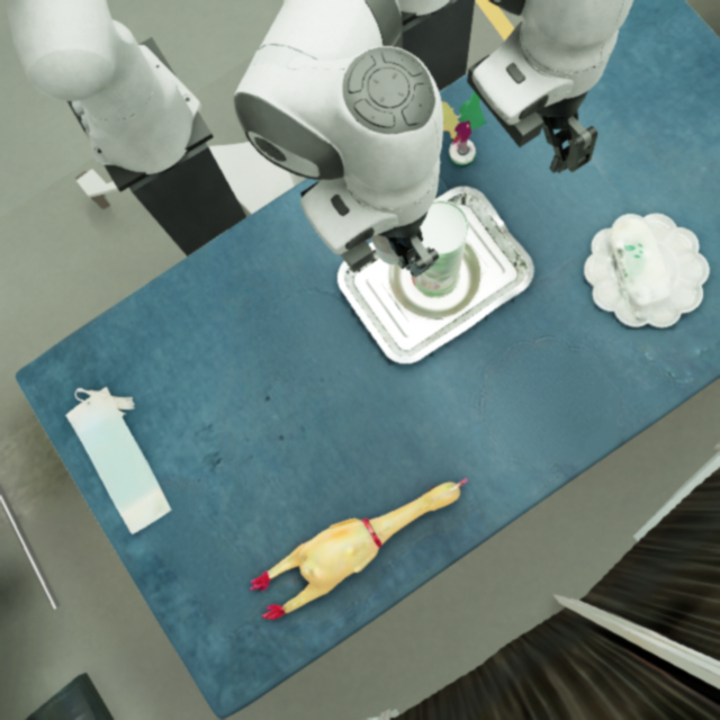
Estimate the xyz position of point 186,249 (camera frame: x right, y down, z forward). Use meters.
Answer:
(-0.334, -0.213, 1.500)

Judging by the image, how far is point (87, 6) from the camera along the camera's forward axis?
2.844 ft

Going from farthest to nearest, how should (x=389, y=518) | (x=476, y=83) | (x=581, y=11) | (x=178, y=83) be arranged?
(x=178, y=83), (x=389, y=518), (x=476, y=83), (x=581, y=11)

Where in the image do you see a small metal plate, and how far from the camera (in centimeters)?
(419, 303), 115.4 centimeters

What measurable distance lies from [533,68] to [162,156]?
0.663m

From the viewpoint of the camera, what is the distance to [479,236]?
3.842 feet

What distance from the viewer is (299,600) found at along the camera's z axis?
107.0cm

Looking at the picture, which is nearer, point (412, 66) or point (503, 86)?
point (412, 66)

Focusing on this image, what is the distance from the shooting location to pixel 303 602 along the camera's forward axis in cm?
107.0

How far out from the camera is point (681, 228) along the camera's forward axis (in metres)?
1.143

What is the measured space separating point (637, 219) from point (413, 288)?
337 millimetres

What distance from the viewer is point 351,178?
2.237 feet

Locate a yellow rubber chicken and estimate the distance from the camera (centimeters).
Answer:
[315, 558], 103.0 centimeters

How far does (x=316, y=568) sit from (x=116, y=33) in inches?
27.89

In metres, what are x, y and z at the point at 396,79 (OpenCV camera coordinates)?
(0.027, -0.211, 0.587)

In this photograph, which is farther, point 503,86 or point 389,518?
point 389,518

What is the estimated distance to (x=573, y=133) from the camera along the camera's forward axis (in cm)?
82.7

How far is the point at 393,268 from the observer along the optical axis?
1.161 meters

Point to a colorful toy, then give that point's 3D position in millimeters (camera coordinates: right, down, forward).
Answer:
(469, 123), at (154, -332, 1096)

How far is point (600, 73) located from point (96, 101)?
65.4 centimetres
